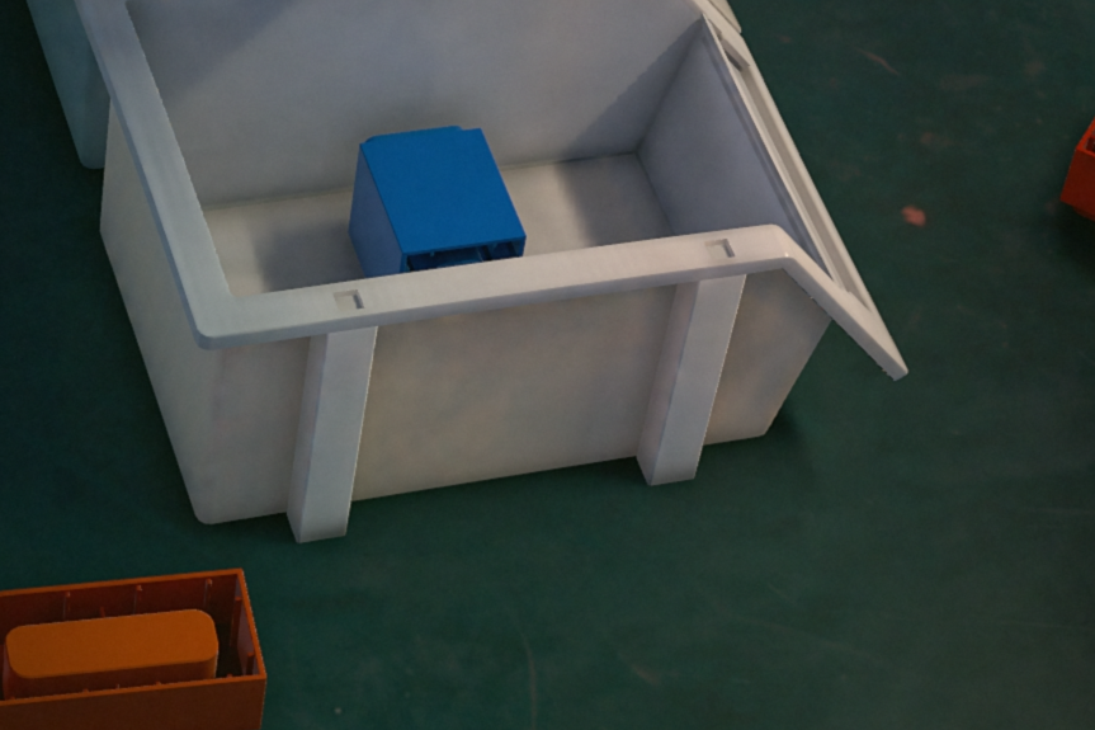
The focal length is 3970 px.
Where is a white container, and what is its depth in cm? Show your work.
Location: (477, 365)
Opposite edges: (114, 271), (801, 159)
Apparent span = √((801 − 114)² + (271 − 159)²) = 696 px
True span ≈ 17.5 cm
Depth = focal length × true span / apparent span = 3970 × 17.5 / 696 = 99.8 cm
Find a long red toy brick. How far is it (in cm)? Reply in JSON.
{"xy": [111, 679], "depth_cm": 88.1}
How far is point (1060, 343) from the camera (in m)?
1.021
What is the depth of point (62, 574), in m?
0.922
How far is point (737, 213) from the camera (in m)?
0.993
